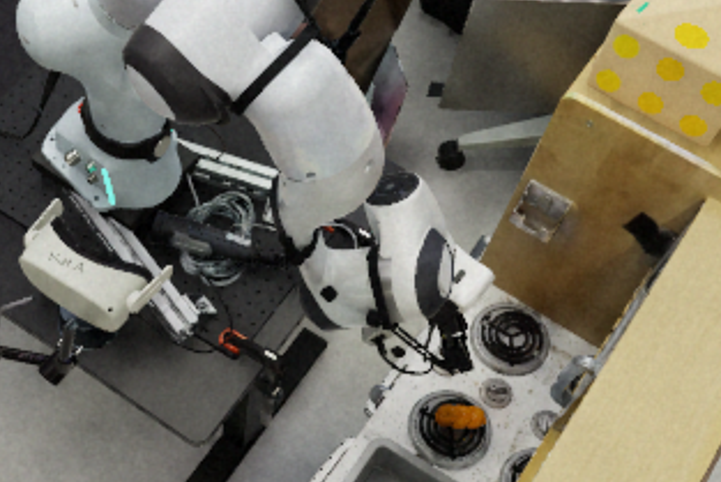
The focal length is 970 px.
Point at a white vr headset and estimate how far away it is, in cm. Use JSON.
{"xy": [95, 277], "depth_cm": 132.4}
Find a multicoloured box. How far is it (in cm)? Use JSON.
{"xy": [664, 54], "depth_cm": 120.2}
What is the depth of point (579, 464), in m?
1.09
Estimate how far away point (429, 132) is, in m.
2.55
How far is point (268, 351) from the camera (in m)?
1.41
